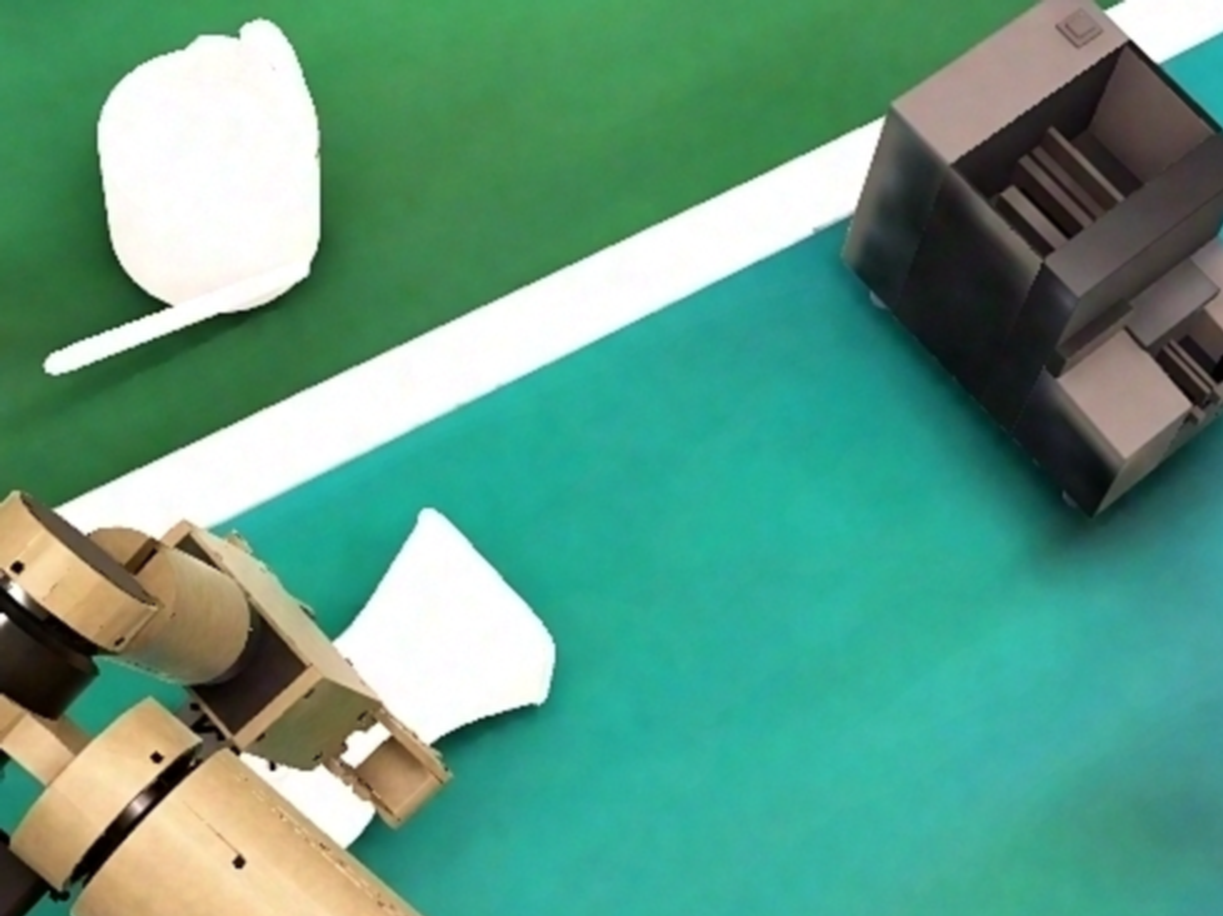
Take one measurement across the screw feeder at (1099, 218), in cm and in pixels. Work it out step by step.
Actual size ~ 17.6 cm
Edge pixels: (945, 367), (1207, 115)
Size in pixels = sqrt((1207 - 945)**2 + (367 - 115)**2) = 364 px
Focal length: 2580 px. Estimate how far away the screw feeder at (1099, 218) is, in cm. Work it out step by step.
Distance from the camera = focal length * actual size / size in pixels = 2580 * 17.6 / 364 = 124.7 cm
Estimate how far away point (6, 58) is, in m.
1.275
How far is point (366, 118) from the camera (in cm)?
130.4
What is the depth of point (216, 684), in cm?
93.4
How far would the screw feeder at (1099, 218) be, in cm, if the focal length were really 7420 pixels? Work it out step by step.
Distance from the camera = focal length * actual size / size in pixels = 7420 * 17.6 / 364 = 358.8 cm
